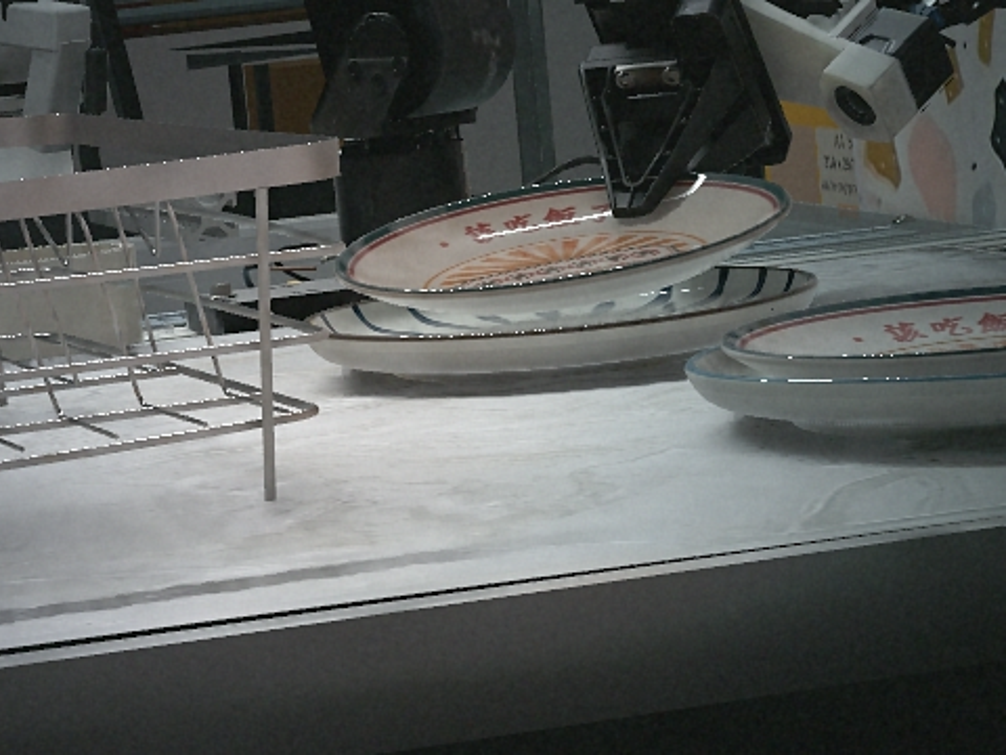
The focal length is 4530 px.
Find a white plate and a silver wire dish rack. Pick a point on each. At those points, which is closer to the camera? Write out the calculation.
White plate: pixel (466, 273), depth ≈ 179.8 cm
Silver wire dish rack: pixel (154, 183), depth ≈ 141.6 cm
Depths: 141.6 < 179.8
Closer: silver wire dish rack
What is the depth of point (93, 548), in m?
1.392
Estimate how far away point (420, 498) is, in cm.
143.1
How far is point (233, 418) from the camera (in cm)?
169.2
